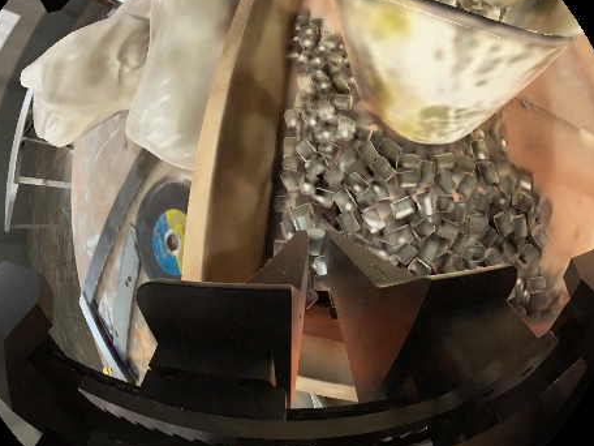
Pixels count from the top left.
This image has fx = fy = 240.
Query: Determine the distance from the steel try square seen at <116, 217> to the off-white plastic bag seen at <89, 89>. Answer in cm. Say it as you would aloud.
Result: fifteen centimetres
Query: Nearer to camera: the off-white plastic bag seen at <89, 89>, or the grey steel flat bar seen at <125, 292>?
Result: the off-white plastic bag
Query: Can you measure the grey steel flat bar seen at <125, 292> to pixel <215, 18>, in cm? Say it as you would aloud.
Result: twenty-eight centimetres
Query: How far back from pixel <283, 278> is pixel <252, 114> along the optical axis, in cm? Say it as you would aloud.
Result: six centimetres
Query: Pixel <493, 153> vs the steel try square seen at <116, 217>: is the first one farther from the camera?
Result: nope
Query: Looking at this photo, would you say pixel <215, 18> is nearer to the camera than pixel <300, 269>?
Result: nope
Query: how far away is pixel <194, 121> from the camera in this shot
Answer in cm. Say it as you would aloud.
Result: twelve centimetres
Query: Tell me the distance from the viewpoint to pixel <55, 131>. Answer in cm. Say it as you would aloud.
Result: fourteen centimetres
